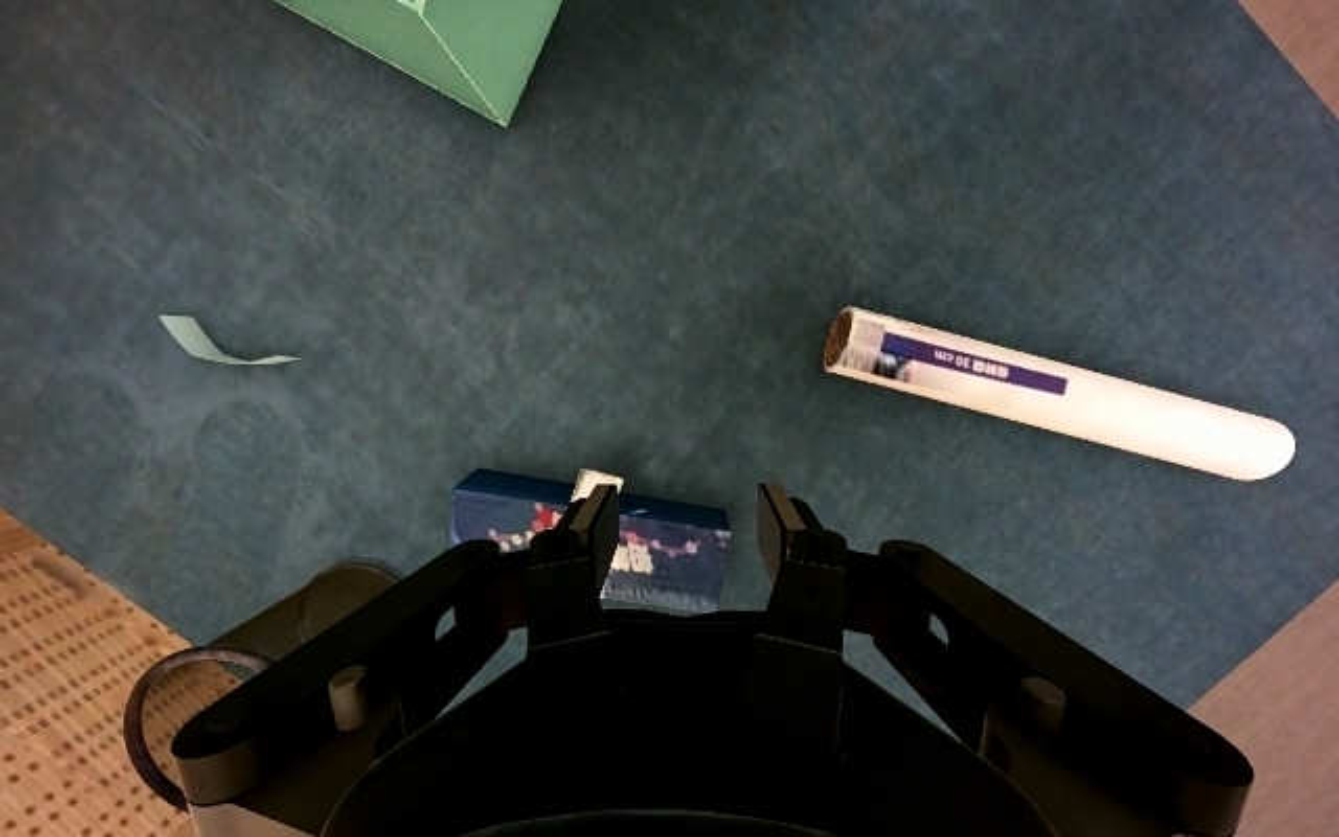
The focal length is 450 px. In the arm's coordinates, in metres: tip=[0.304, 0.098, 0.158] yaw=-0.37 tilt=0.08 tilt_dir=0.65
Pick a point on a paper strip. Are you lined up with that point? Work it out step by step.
Paper strip: pixel (197, 340)
Spot straight below the gripper: (680, 439)
Error right in the image ~ -0.284 m
Error up in the image ~ 0.065 m
Image right, in the arm's axes = (cos(yaw), sin(yaw)) = (cos(-0.37), sin(-0.37)) = (0.932, -0.362)
Image up, in the arm's axes = (-sin(yaw), cos(yaw)) = (0.362, 0.932)
Move = error right * image right + error up * image up = -0.284 * (0.932, -0.362) + 0.065 * (0.362, 0.932) = (-0.241, 0.163) m
Goal = tip + move = (0.304, 0.098) + (-0.241, 0.163) = (0.063, 0.261) m
Length of the move = sqrt((-0.241)**2 + 0.163**2) = 0.291 m
Lined up (within 0.02 m)? 0.291 >= 0.02, so no
